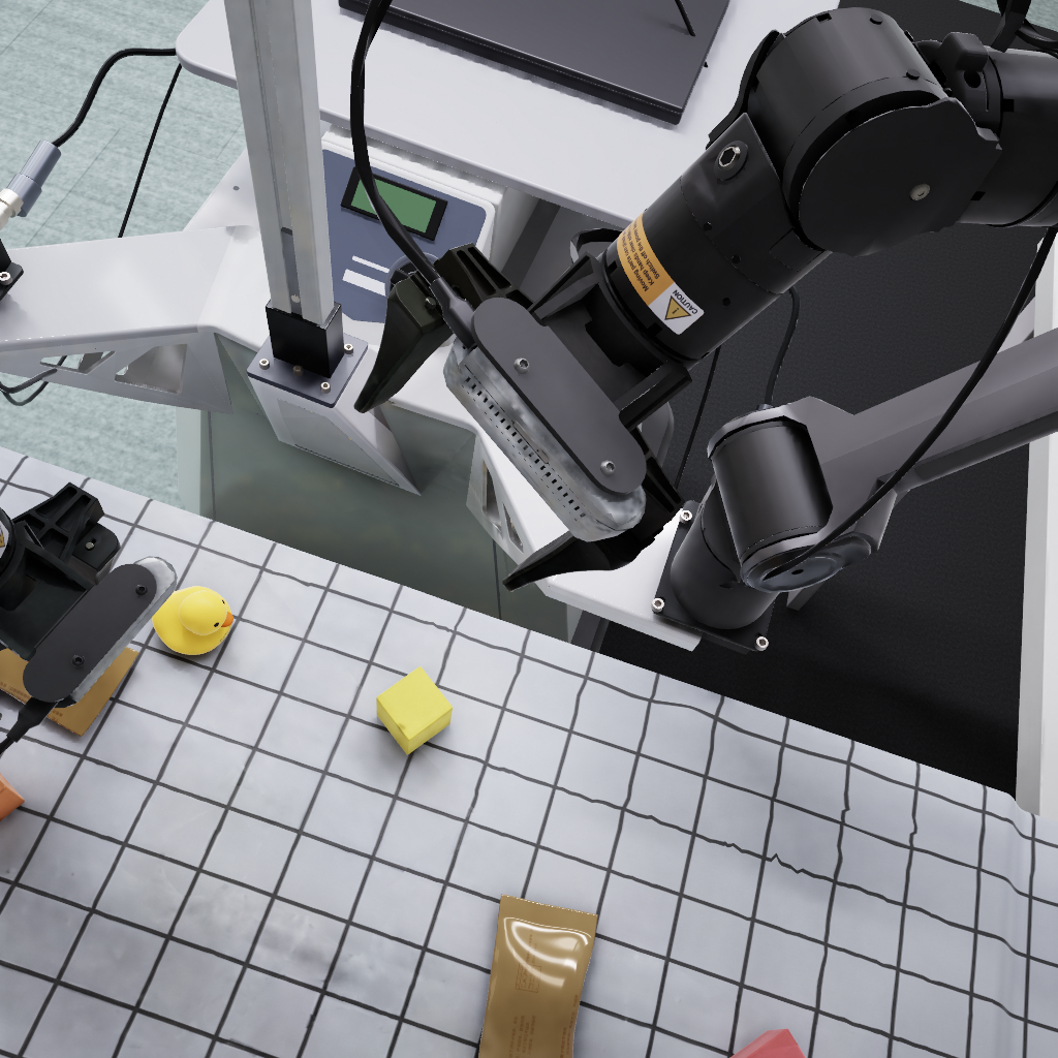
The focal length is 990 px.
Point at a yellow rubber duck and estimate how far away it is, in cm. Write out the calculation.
Position in the image: (176, 624)
Edge pixels: (167, 646), (220, 594)
Apparent size = √((220 − 167)² + (646 − 594)²) = 74 px
Actual size ≈ 4.9 cm
Depth = focal length × actual size ÷ apparent size = 990 × 4.9 ÷ 74 = 65.6 cm
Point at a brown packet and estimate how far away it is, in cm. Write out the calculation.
Position in the image: (524, 1004)
Edge pixels: (489, 975), (582, 989)
Apparent size = √((582 − 489)² + (989 − 975)²) = 94 px
Actual size ≈ 5.5 cm
Depth = focal length × actual size ÷ apparent size = 990 × 5.5 ÷ 94 = 57.9 cm
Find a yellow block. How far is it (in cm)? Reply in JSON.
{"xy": [425, 711], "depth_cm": 62.1}
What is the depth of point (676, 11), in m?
0.906
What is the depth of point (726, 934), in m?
0.615
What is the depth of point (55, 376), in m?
0.798
